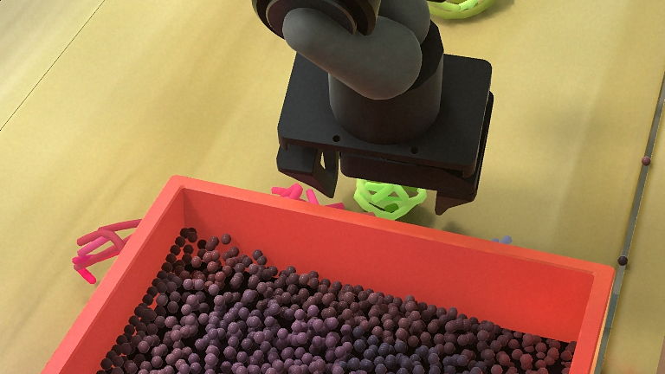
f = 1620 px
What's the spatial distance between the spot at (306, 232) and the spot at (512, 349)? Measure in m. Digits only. 0.119
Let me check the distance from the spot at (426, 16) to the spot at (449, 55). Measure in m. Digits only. 0.064
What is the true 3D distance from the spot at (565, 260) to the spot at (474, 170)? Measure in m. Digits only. 0.066
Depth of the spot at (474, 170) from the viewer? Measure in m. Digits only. 0.818
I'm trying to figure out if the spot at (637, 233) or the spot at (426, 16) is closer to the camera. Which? spot at (426, 16)
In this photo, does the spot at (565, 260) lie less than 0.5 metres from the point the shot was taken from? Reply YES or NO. NO.
